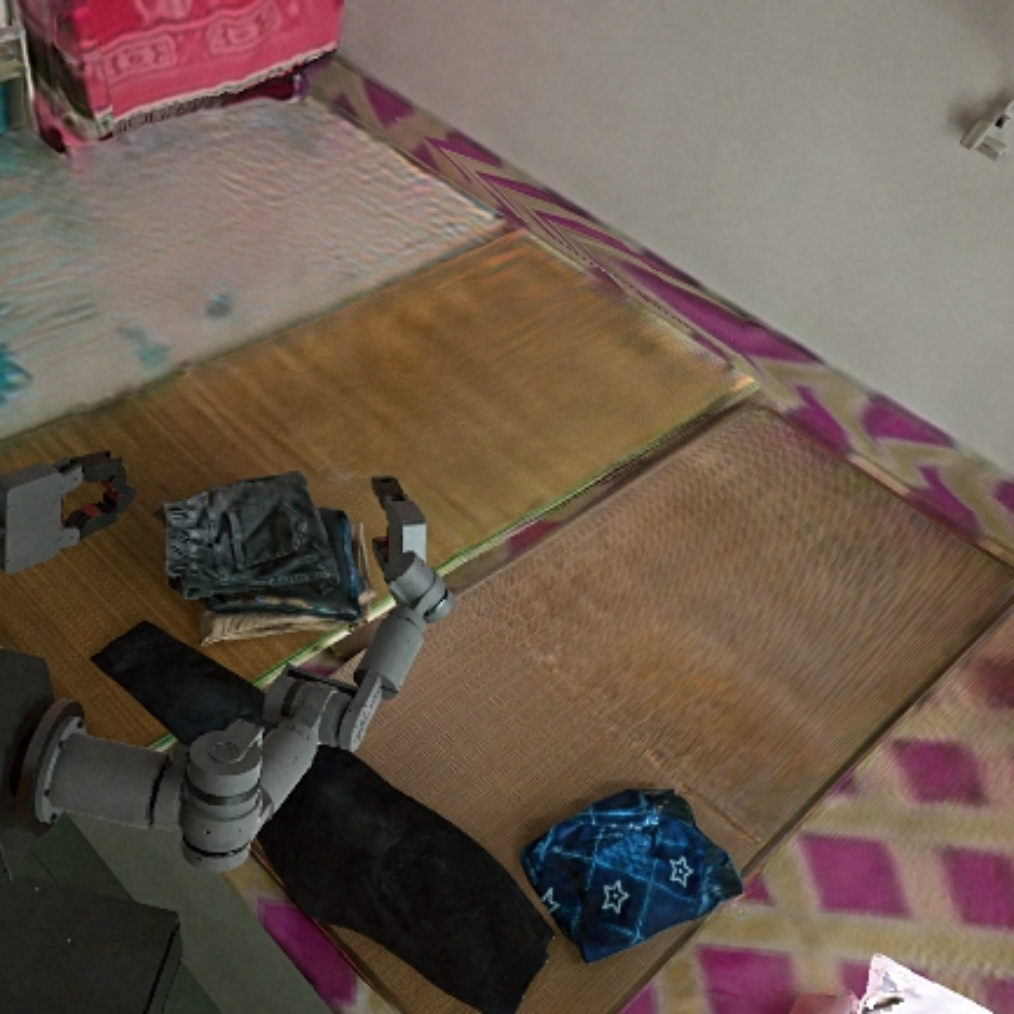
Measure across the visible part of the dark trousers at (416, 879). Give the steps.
Real size ≈ 24.7 cm
Opposite edges: (374, 941), (455, 824)
Size in pixels = √((455 - 374)² + (941 - 824)²) = 142 px
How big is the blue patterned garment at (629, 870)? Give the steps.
Real size ≈ 24.6 cm
Opposite edges: (592, 803), (664, 931)
Size in pixels = √((664 - 592)² + (931 - 803)²) = 147 px
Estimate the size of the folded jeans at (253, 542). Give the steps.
Real size ≈ 32.2 cm
Opposite edges: (164, 561), (325, 528)
Size in pixels = √((325 - 164)² + (561 - 528)²) = 164 px
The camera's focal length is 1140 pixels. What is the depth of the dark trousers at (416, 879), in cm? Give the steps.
Depth = focal length · real size / size in pixels = 1140 · 24.7 / 142 = 198.3 cm
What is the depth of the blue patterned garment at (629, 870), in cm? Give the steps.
Depth = focal length · real size / size in pixels = 1140 · 24.6 / 147 = 190.8 cm
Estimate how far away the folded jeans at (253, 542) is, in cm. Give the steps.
Depth = focal length · real size / size in pixels = 1140 · 32.2 / 164 = 223.8 cm
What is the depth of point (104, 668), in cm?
209.0
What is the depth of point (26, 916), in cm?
203.4
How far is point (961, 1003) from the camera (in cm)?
161.5
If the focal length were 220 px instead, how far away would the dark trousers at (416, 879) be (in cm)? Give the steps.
Depth = focal length · real size / size in pixels = 220 · 24.7 / 142 = 38.3 cm
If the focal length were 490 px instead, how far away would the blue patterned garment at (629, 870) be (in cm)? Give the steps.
Depth = focal length · real size / size in pixels = 490 · 24.6 / 147 = 82.0 cm
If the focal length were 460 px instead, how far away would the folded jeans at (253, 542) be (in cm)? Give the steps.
Depth = focal length · real size / size in pixels = 460 · 32.2 / 164 = 90.3 cm
